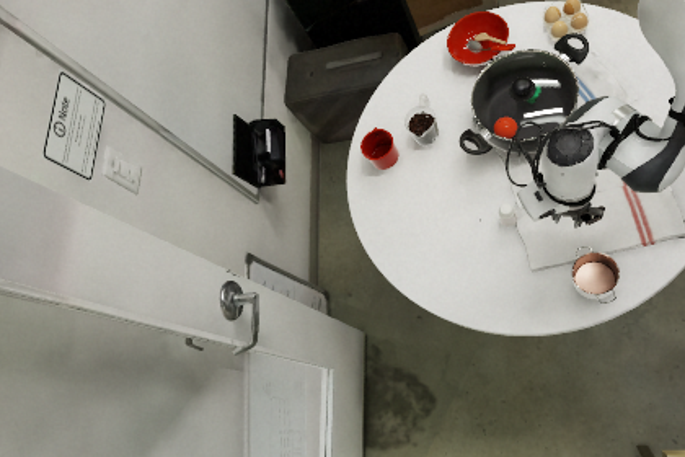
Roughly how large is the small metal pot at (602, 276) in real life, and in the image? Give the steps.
Physical span ≈ 10.7 cm
Edges: (589, 298), (600, 253)
Span in the image = √((600 - 589)² + (298 - 253)²) = 46 px
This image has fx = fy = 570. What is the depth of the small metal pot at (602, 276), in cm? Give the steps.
Depth = focal length · physical span / span in the image = 570 · 10.7 / 46 = 132.6 cm
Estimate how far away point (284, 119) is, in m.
2.198
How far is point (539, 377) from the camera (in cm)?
190.3
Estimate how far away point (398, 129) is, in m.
1.580
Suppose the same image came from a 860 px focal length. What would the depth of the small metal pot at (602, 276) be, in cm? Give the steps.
Depth = focal length · physical span / span in the image = 860 · 10.7 / 46 = 200.0 cm
